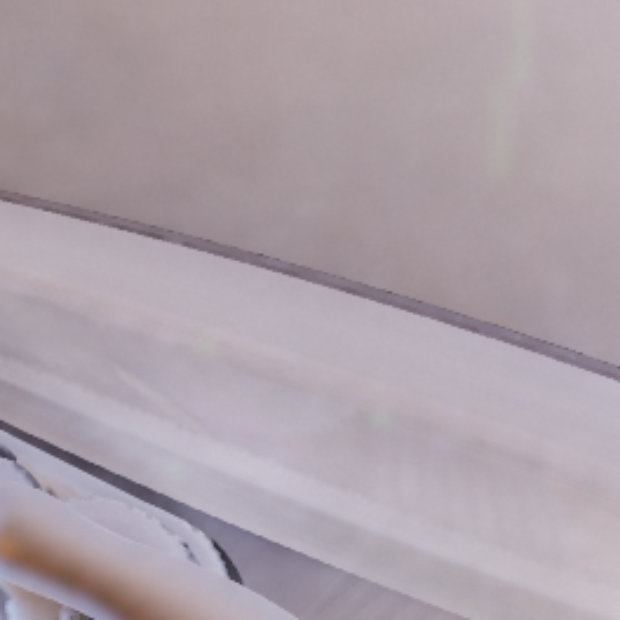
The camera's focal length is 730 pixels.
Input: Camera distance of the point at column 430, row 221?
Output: Depth: 11.3 cm.
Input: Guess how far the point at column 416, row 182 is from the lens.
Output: About 10.9 cm from the camera.
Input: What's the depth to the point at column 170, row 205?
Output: Its depth is about 14.2 cm.
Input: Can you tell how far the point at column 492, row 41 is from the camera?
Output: Roughly 8.5 cm from the viewpoint.
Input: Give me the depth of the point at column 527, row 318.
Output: 11.9 cm.
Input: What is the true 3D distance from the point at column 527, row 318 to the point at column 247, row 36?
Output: ~6.3 cm
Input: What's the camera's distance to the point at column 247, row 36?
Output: Close to 10.2 cm.
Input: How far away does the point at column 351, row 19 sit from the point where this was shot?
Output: Roughly 9.2 cm.
